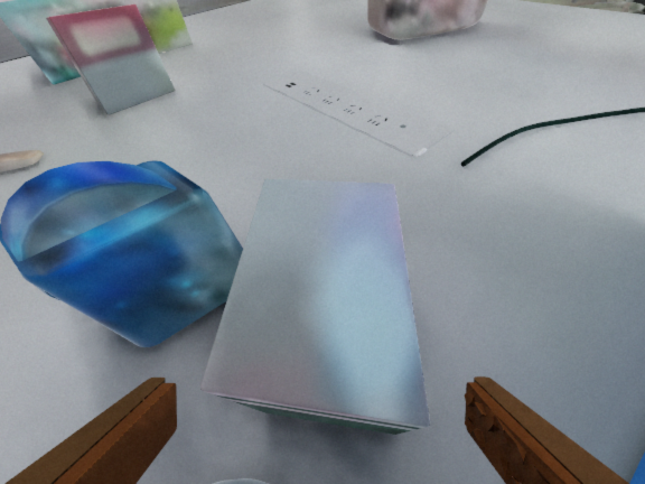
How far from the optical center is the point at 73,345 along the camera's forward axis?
17.8 cm

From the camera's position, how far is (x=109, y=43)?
1.161 ft

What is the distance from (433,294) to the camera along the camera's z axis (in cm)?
18.2

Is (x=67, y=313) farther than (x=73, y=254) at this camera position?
Yes

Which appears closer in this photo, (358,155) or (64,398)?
(64,398)

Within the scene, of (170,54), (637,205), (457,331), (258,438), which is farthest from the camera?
(170,54)

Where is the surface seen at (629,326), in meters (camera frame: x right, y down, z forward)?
(0.181, 0.050, 0.160)

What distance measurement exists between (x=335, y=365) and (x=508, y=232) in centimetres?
19.2

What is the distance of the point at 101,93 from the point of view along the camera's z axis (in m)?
0.373

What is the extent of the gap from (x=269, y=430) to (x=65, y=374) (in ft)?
0.431

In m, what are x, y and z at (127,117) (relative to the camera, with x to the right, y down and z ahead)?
(-0.271, -0.173, 0.383)

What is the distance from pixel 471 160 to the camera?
0.865 ft

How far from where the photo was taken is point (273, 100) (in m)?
0.384

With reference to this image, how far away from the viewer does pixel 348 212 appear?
128 millimetres

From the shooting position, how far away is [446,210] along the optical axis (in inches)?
9.02

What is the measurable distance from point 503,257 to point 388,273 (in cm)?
13.8

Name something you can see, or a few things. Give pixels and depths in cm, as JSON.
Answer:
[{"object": "carton", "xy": [354, 355], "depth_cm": 8.8}]

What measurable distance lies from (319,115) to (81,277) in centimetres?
30.3
